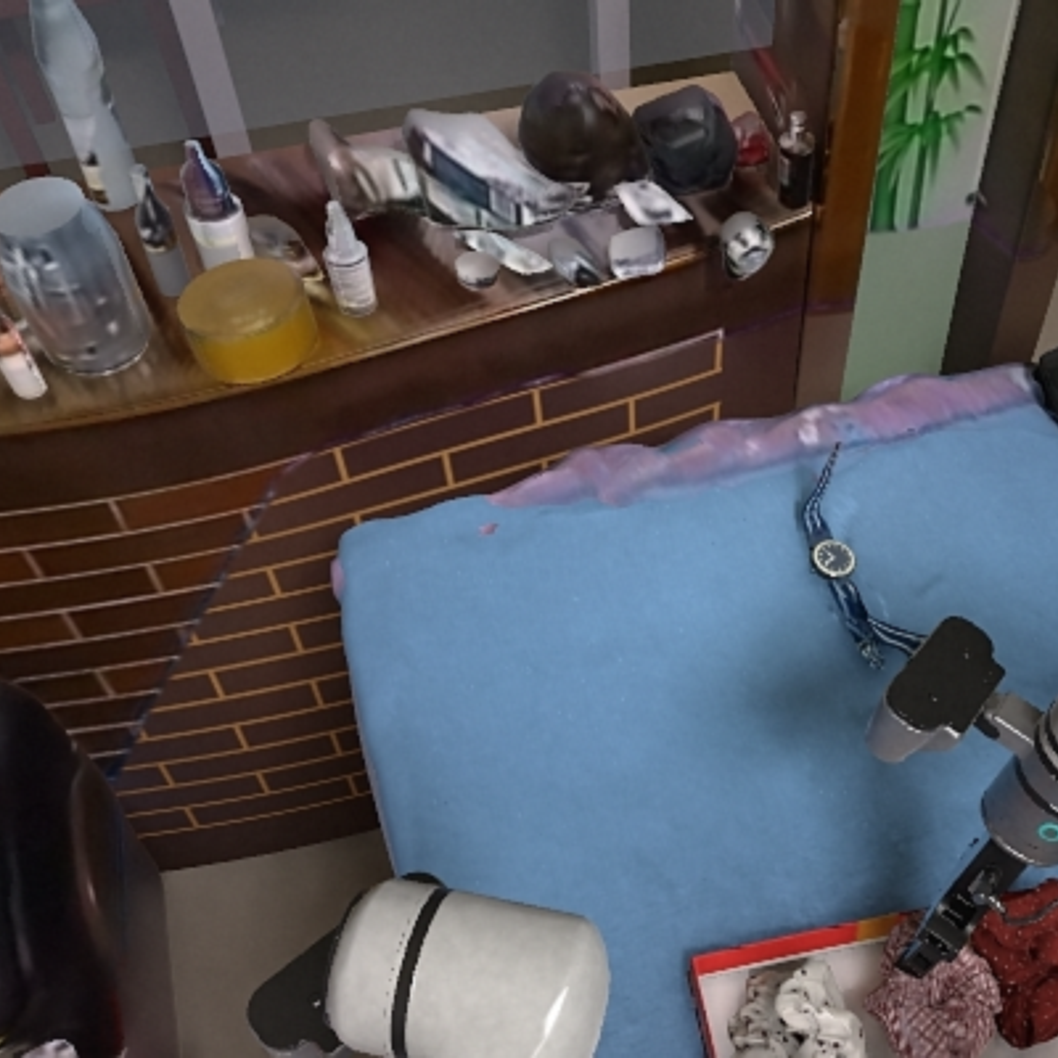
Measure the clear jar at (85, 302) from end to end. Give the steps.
Real size ≈ 16.4 cm
Edge pixels: (18, 185), (124, 369)
Size in the image = √((124 - 18)² + (369 - 185)²) = 212 px
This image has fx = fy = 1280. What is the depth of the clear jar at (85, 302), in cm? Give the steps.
Distance = focal length × real size / size in the image = 1280 × 16.4 / 212 = 99.0 cm
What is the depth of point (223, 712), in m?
1.469
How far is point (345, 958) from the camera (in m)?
0.413
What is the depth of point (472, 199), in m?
1.182
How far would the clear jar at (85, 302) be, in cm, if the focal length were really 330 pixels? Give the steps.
Distance = focal length × real size / size in the image = 330 × 16.4 / 212 = 25.5 cm
